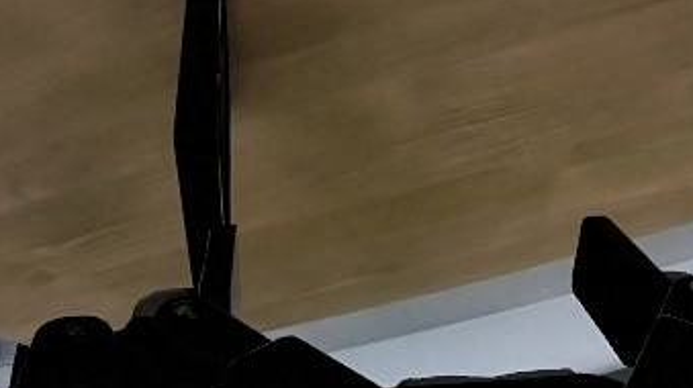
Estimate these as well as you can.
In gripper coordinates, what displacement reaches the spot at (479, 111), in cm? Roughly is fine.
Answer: 12 centimetres right, 5 centimetres down, 31 centimetres forward
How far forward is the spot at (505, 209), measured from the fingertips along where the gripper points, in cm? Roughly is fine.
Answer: about 37 centimetres
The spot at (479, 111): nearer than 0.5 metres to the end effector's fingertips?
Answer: yes
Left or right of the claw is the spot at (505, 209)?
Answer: right
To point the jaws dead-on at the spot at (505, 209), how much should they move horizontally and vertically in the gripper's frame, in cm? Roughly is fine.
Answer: 17 centimetres right, 15 centimetres down
